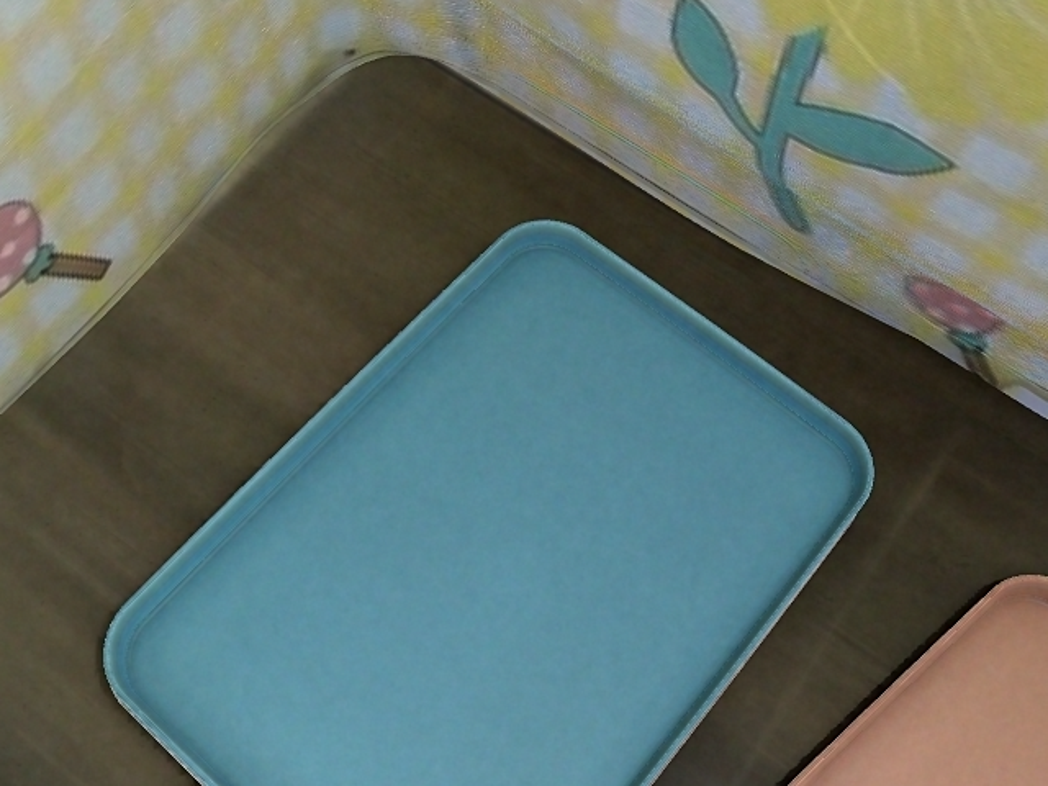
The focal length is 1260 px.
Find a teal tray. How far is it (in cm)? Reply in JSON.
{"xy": [549, 498], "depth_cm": 57.8}
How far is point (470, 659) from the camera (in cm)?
54.5
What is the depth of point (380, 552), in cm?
56.4
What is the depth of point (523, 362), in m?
0.61
